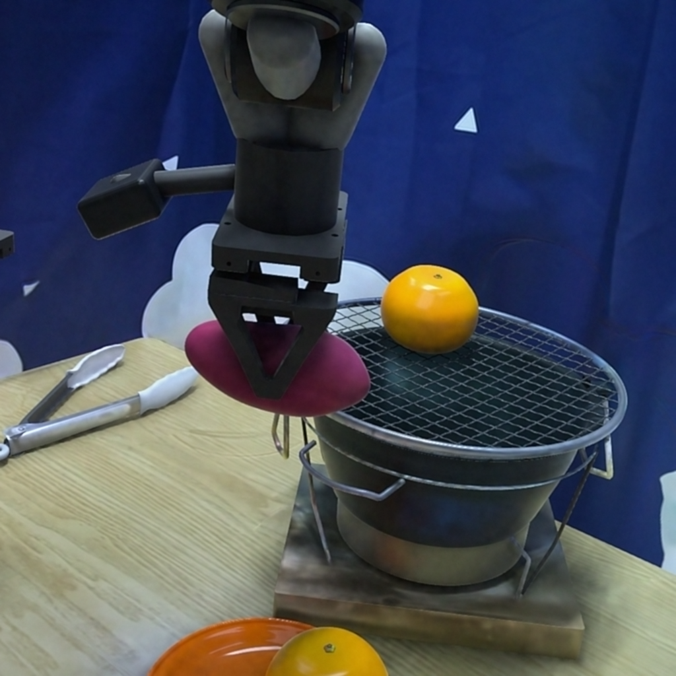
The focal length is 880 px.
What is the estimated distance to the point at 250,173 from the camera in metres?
0.448

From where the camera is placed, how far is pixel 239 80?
1.292 feet

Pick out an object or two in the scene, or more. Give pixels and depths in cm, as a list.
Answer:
- round charcoal grill (465,525): 59.9 cm
- orange mandarin (420,322): 65.2 cm
- round wire grill (583,440): 56.0 cm

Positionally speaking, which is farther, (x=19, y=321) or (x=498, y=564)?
(x=19, y=321)

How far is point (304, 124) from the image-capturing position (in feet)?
1.426

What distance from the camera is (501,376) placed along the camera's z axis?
742 mm

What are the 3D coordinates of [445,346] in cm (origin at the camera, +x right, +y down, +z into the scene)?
(8.1, 0.6, 66.3)

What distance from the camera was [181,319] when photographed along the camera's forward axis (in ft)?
3.566

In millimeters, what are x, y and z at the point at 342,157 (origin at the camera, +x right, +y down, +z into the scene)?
(2, -95, 459)

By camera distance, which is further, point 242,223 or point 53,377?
point 53,377

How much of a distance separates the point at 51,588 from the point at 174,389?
32.2cm

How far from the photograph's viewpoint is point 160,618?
0.630 meters

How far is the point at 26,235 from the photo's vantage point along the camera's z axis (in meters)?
0.908

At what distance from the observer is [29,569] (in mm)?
669

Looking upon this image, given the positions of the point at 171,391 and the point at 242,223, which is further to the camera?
the point at 171,391

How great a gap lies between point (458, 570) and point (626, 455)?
0.781 ft

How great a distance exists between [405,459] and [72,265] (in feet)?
1.818

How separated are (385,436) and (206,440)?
1.234 ft
